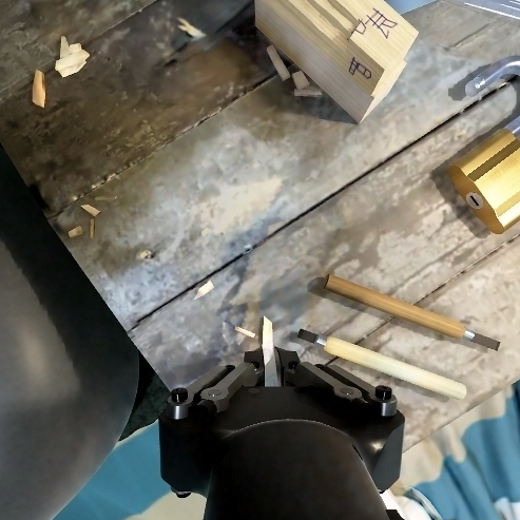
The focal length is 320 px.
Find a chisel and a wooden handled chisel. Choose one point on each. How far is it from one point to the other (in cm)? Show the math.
Chisel: pixel (348, 353), depth ≈ 22.8 cm
Wooden handled chisel: pixel (416, 315), depth ≈ 22.8 cm
Offset in the image plane ≈ 5.5 cm
Depth offset = 22.8 - 22.8 = 0.0 cm
Total distance = sqrt(offset in the image plane^2 + depth offset^2) = sqrt(5.5^2 + 0.0^2) = 5.5 cm
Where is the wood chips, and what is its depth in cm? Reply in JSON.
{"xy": [74, 53], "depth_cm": 23.4}
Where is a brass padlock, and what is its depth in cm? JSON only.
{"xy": [497, 195], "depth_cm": 22.4}
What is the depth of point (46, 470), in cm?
27.8
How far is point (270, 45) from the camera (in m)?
0.239
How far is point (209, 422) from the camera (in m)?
0.115
